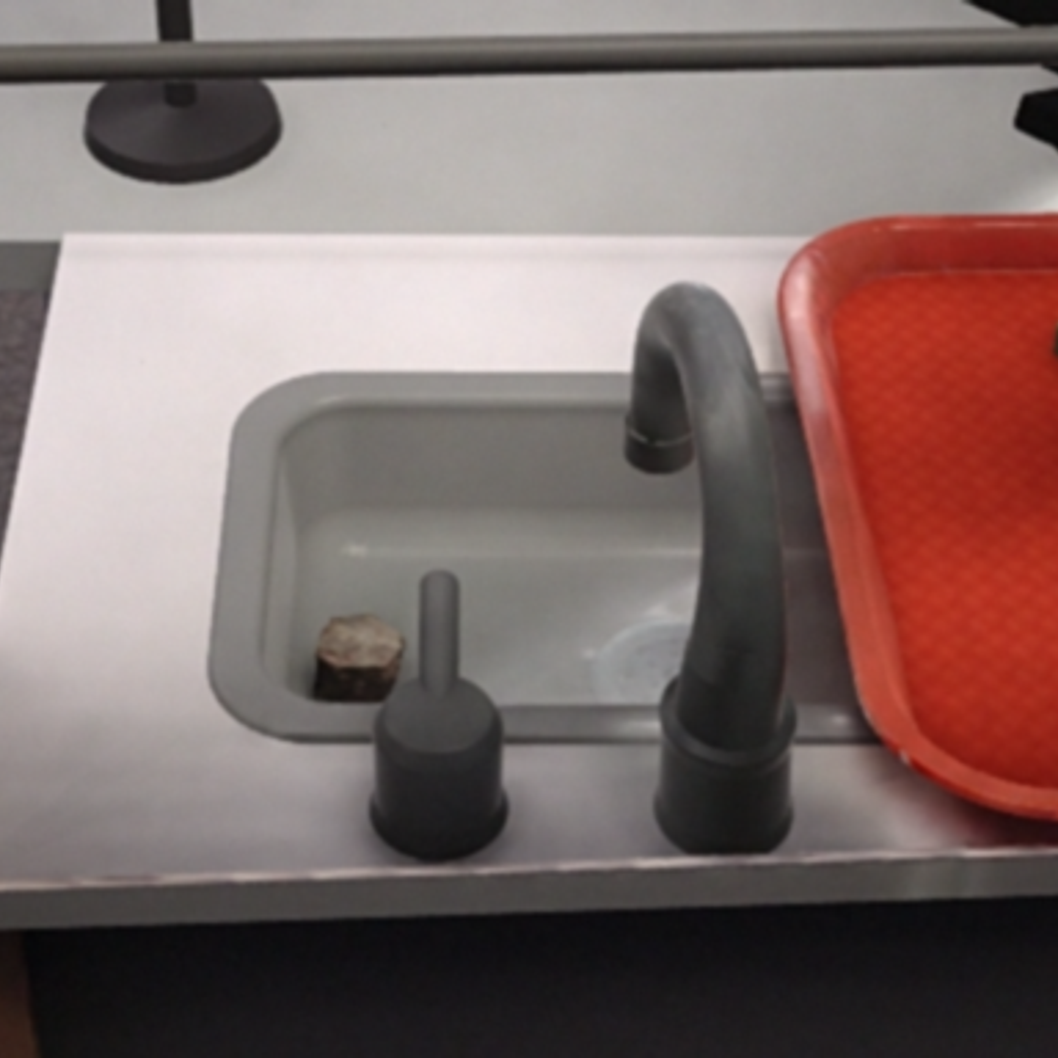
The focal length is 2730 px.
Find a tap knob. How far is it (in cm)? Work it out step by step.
Pixel: (420, 737)
Endpoints: (439, 571), (439, 862)
Apparent size = 862 − 571 = 291 px
Actual size ≈ 8.6 cm
Distance from the camera = focal length × actual size ÷ apparent size = 2730 × 8.6 ÷ 291 = 80.7 cm
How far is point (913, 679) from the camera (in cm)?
85.3
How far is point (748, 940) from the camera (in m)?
0.863
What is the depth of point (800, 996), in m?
0.881
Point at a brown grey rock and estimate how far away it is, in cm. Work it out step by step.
Pixel: (343, 665)
Endpoints: (317, 658), (401, 658)
Apparent size = 401 − 317 = 84 px
Actual size ≈ 2.8 cm
Distance from the camera = focal length × actual size ÷ apparent size = 2730 × 2.8 ÷ 84 = 91.0 cm
